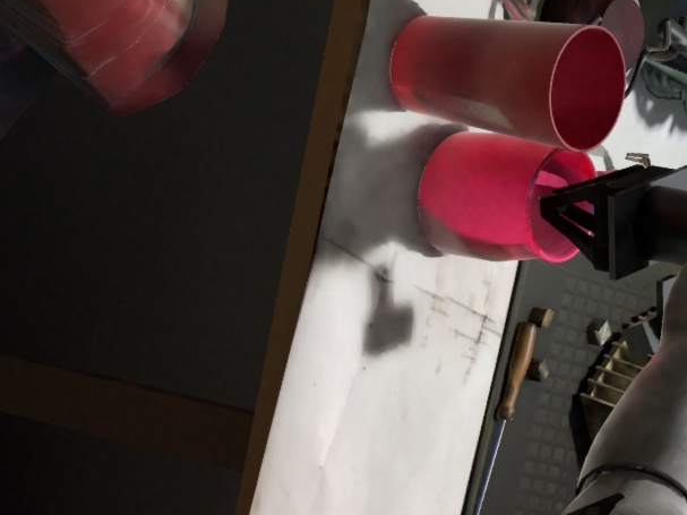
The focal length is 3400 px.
1. Estimate the actual length of the red container. Reply in plain English.
I'd put the red container at 0.18 m.
2. Please work out how wide the red container is. Reply in plain English.
I'd say 0.09 m.
